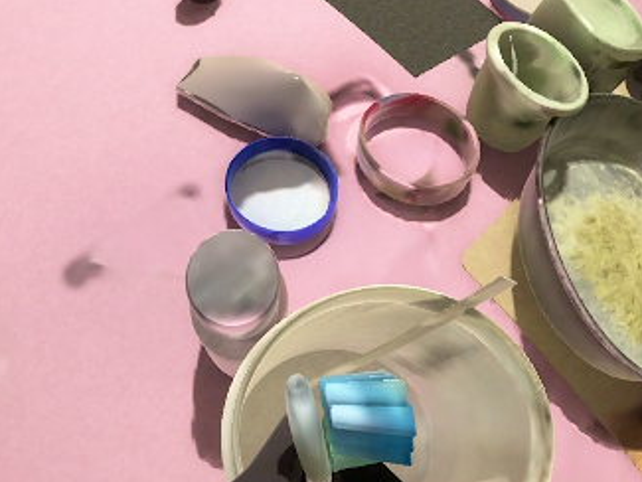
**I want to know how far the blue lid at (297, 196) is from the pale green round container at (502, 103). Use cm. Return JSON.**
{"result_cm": 15.7}

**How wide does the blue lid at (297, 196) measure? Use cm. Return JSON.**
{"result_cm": 7.3}

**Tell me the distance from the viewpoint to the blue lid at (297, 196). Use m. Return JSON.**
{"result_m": 0.327}

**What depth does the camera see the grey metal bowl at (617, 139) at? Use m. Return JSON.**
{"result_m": 0.354}

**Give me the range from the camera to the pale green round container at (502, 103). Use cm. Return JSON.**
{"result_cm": 31.3}

